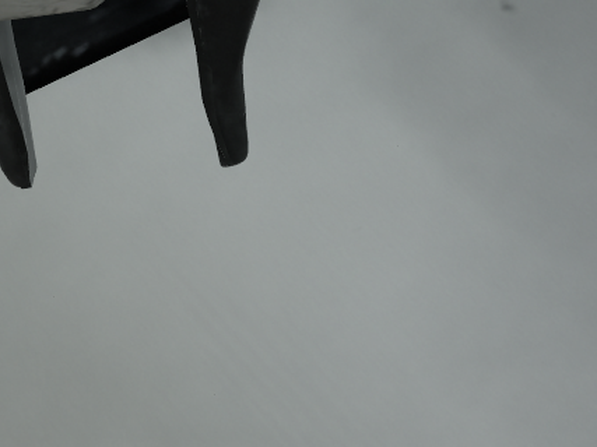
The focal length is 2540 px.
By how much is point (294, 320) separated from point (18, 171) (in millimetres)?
161

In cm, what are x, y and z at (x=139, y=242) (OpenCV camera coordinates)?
(-4.3, 0.5, 69.1)

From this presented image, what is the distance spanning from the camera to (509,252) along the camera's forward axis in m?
0.691

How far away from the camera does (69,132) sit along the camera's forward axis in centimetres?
71.8

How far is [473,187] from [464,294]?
0.128 ft

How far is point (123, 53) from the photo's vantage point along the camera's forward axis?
0.739 metres

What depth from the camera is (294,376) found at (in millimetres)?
661

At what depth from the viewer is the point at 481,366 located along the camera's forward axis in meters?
0.665

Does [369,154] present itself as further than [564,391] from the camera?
Yes

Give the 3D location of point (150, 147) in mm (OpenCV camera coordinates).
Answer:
(-42, -21, 714)

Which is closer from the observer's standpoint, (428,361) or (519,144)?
(428,361)

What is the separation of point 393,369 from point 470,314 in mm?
28

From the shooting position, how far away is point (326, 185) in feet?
2.317

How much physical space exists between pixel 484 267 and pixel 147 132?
105 mm

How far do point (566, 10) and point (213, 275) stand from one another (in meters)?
0.148

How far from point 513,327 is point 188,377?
0.088 metres

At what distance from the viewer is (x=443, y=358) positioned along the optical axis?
26.23 inches

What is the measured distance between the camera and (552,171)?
28.02 inches

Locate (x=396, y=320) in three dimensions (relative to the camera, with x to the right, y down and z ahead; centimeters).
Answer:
(2.6, 2.6, 67.4)

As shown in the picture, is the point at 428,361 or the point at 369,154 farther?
the point at 369,154

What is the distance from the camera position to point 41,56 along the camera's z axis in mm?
733
